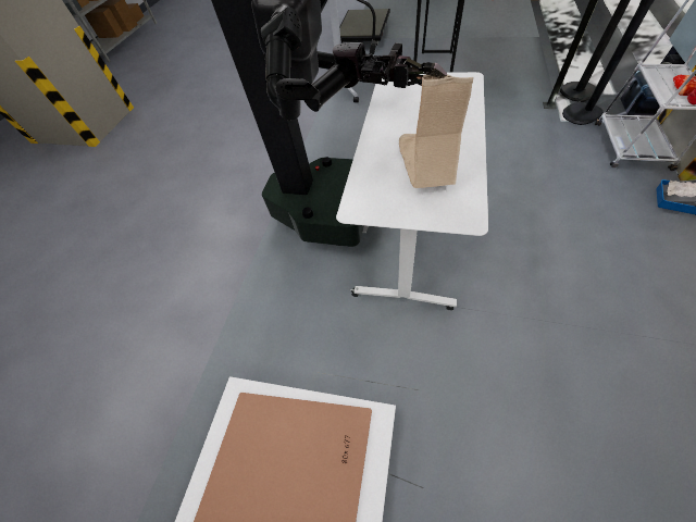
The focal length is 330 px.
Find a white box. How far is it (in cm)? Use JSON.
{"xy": [373, 460], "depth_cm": 145.1}
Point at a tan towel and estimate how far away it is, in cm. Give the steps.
Pixel: (440, 101)
Edge pixels: (423, 188), (442, 76)
Apparent size = sqrt((442 - 423)**2 + (188 - 76)**2) = 114 px
True size ~ 40.2 cm
Distance from the camera = focal length * true size / apparent size = 330 * 40.2 / 114 = 116.4 cm
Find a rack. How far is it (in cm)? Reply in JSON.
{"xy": [663, 102], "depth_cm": 207.6}
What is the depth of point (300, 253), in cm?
225.8
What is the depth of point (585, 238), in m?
2.116
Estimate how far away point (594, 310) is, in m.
1.842
